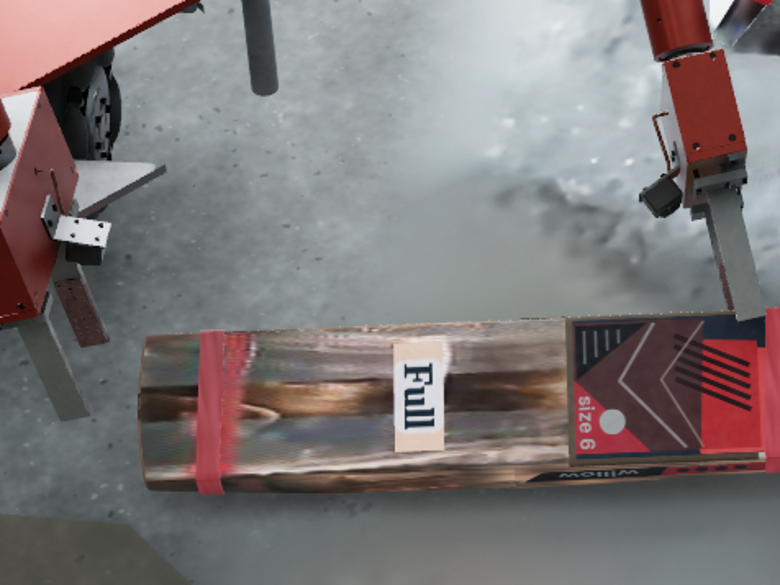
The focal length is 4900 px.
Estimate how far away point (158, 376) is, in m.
3.43
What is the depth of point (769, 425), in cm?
339.6
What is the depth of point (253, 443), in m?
3.40
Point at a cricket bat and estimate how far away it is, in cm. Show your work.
Pixel: (223, 403)
Endpoints: (677, 313), (683, 476)
Size in the image = √((683 − 677)² + (476 − 313)²) = 163 px
Physical size ≈ 11.7 cm
Depth = focal length × physical size / size in the image = 4900 × 11.7 / 163 = 351.7 cm
